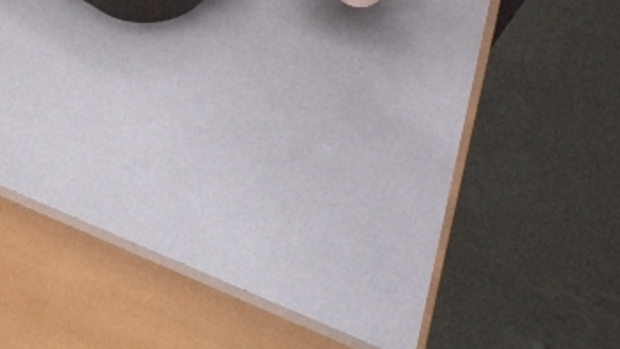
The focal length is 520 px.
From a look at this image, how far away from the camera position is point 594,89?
129.1cm

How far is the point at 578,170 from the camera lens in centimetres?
116.0

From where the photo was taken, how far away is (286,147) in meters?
0.331

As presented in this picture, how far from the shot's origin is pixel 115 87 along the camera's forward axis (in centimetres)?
32.8

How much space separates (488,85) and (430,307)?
1.010 m

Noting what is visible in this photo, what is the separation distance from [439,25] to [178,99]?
0.209m

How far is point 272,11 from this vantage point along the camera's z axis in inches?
15.40

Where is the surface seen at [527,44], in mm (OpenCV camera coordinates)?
(497, -306, 1329)

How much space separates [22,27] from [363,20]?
0.251 metres

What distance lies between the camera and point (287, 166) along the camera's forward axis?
324 millimetres

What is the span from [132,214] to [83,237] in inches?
1.44

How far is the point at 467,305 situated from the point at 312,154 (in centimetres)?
71.6

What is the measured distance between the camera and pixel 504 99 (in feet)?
4.016

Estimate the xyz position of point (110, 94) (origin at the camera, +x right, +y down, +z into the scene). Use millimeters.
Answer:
(-132, -53, 325)

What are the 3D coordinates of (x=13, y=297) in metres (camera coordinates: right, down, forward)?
(-0.166, 0.069, 0.266)

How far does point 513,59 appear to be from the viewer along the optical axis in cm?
129.6

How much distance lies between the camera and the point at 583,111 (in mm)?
1248

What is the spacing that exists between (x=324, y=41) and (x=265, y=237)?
0.163 metres
